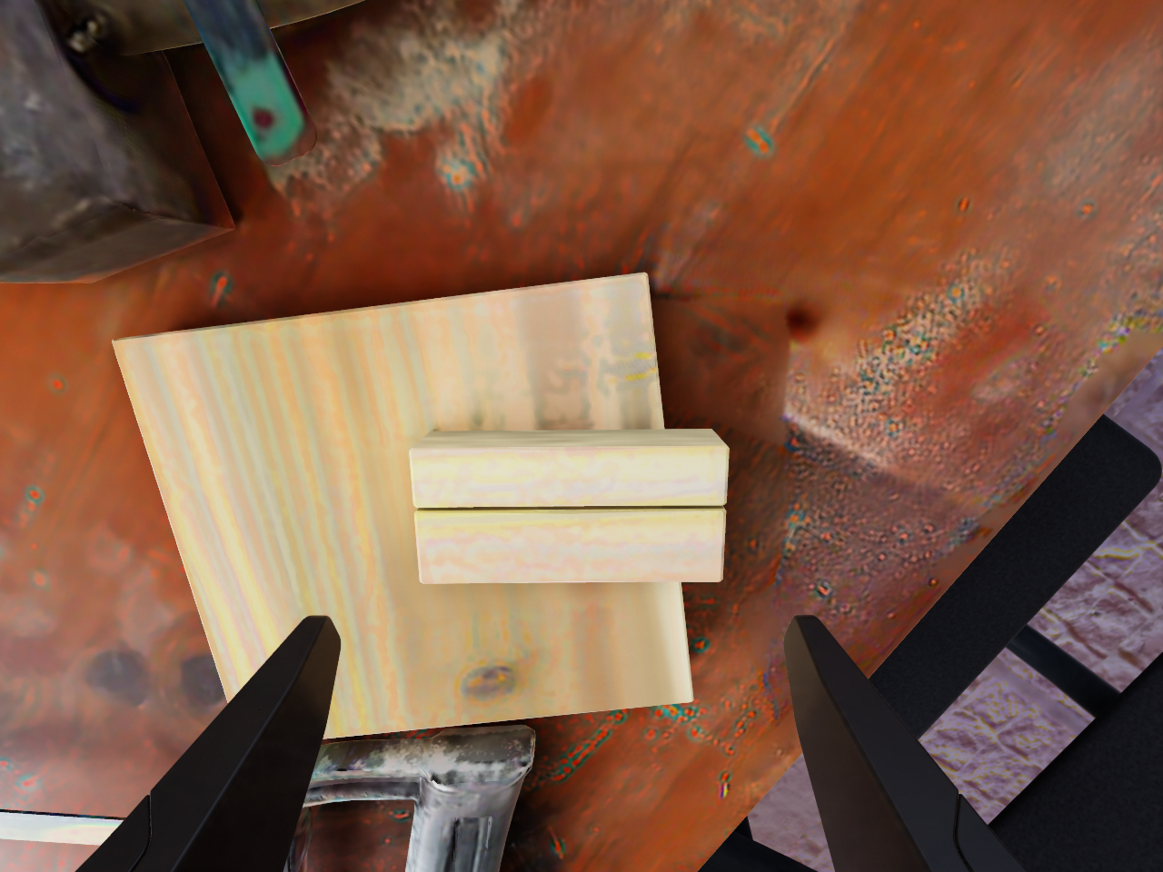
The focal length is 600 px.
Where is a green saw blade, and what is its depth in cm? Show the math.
Location: (273, 95)
Edge pixels: (224, 87), (284, 58)
Size in the image = √((284 - 224)² + (87 - 58)²) = 67 px
True size ≈ 1.3 cm
Depth = focal length × true size / size in the image = 600 × 1.3 / 67 = 11.6 cm
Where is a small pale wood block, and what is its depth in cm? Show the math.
Location: (490, 513)
Edge pixels: (416, 507), (722, 505)
Size in the image = √((722 - 416)² + (507 - 505)²) = 306 px
True size ≈ 7.2 cm
Depth = focal length × true size / size in the image = 600 × 7.2 / 306 = 14.1 cm
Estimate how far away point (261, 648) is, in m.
0.170
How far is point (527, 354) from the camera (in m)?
0.149
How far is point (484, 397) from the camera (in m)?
0.152
